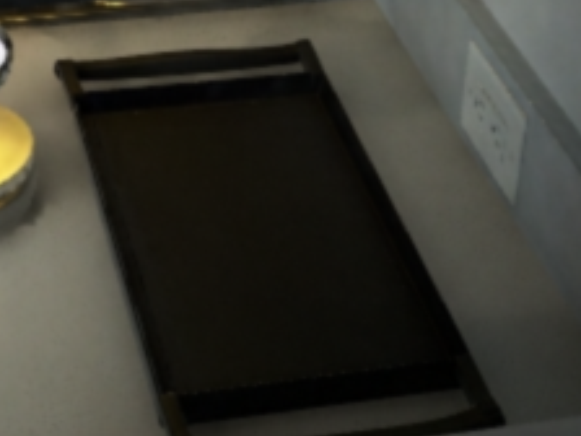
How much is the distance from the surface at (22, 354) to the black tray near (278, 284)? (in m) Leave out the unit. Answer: 0.19
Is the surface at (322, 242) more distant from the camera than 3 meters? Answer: No
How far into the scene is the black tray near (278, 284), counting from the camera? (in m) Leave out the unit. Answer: 1.30
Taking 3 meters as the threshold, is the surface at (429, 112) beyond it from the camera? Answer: No
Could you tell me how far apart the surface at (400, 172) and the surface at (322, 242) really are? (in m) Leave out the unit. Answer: 0.14
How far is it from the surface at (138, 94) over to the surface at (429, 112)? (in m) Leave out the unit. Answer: 0.25
